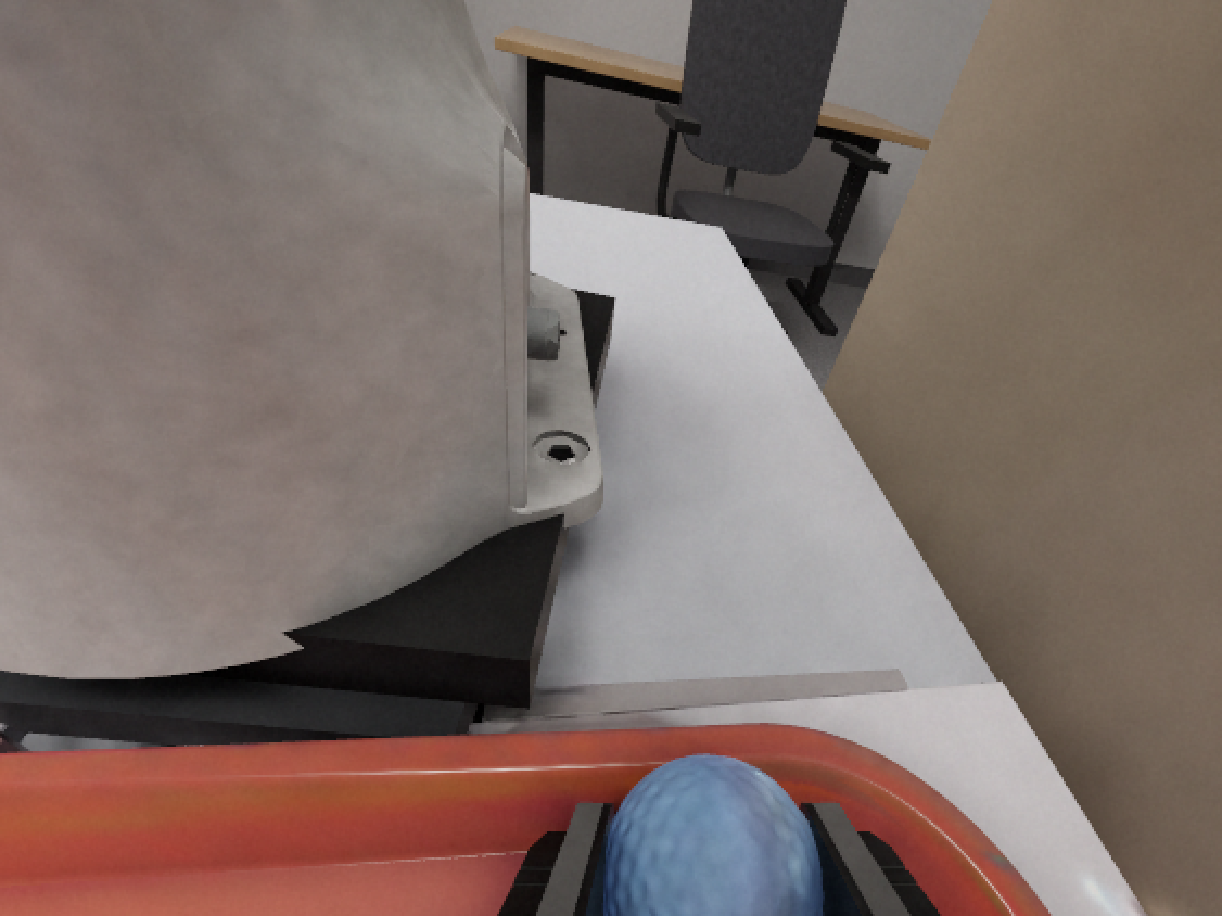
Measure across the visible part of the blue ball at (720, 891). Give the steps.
Real size ≈ 3.6 cm
Opposite edges: (603, 891), (822, 891)
Size in pixels = 822 - 603 = 219 px
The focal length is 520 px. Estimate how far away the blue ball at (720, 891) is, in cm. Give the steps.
Depth = focal length × real size / size in pixels = 520 × 3.6 / 219 = 8.5 cm
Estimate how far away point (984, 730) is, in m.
0.161
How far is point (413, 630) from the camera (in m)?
0.110
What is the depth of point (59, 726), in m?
0.114
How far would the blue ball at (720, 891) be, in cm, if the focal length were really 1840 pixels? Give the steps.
Depth = focal length × real size / size in pixels = 1840 × 3.6 / 219 = 30.2 cm
